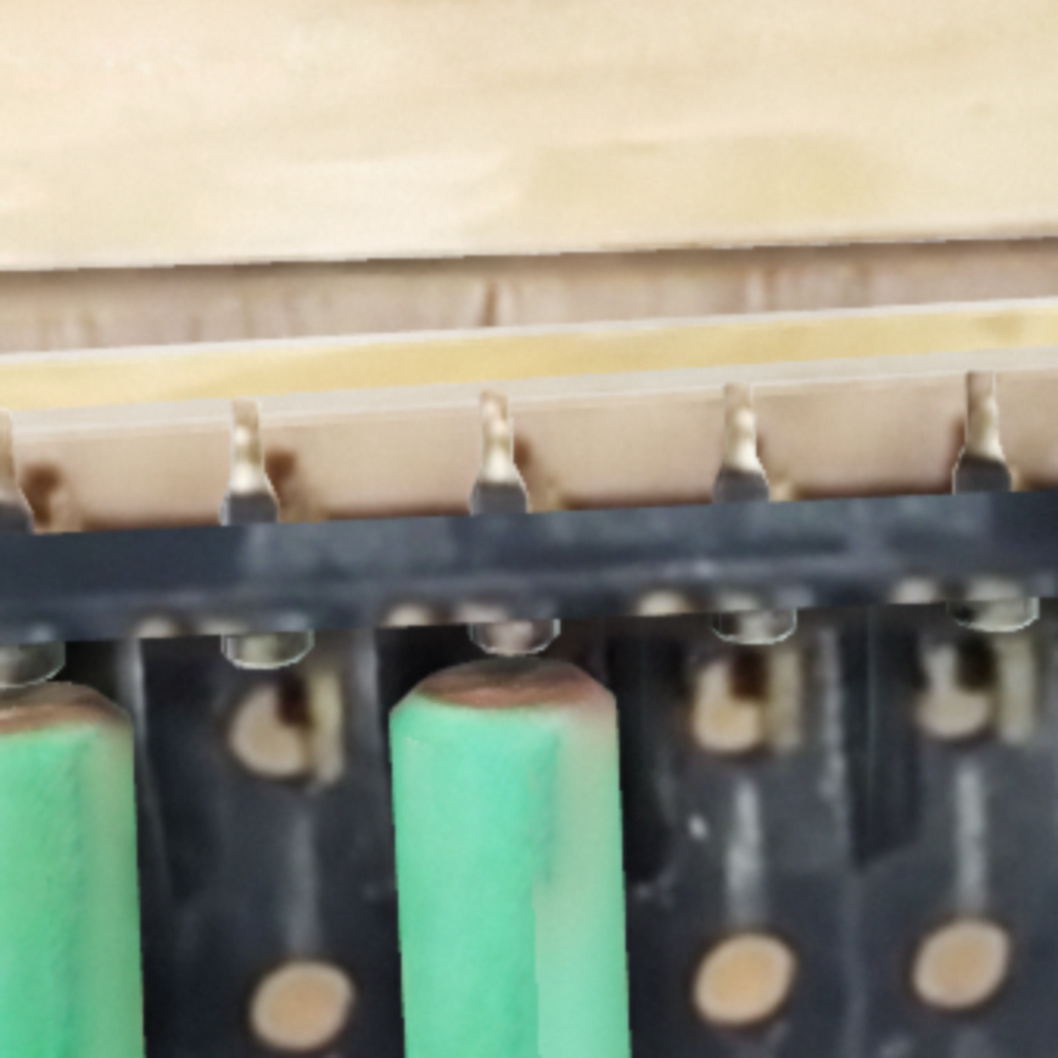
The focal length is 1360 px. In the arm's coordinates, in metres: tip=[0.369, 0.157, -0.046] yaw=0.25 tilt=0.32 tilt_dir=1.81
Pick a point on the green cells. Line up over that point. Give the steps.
Green cells: pixel (471, 732)
Where the gripper would land: (477, 408)
Error right in the picture ≈ -0.003 m
Error up in the picture ≈ -0.024 m
Picture right, in the arm's axes = (cos(yaw), sin(yaw)) = (cos(0.25), sin(0.25)) = (0.969, 0.247)
Picture up, in the arm's axes = (-sin(yaw), cos(yaw)) = (-0.247, 0.969)
Move = error right · picture right + error up · picture up = -0.003 · (0.969, 0.247) + (-0.024) · (-0.247, 0.969) = (0.003, -0.024) m
New position = tip + move = (0.369, 0.157) + (0.003, -0.024) = (0.372, 0.133) m
Length of the move = √(0.003² + (-0.024)²) = 0.024 m
Already lined up (within 0.02 m)? 0.024 ≥ 0.02, so no
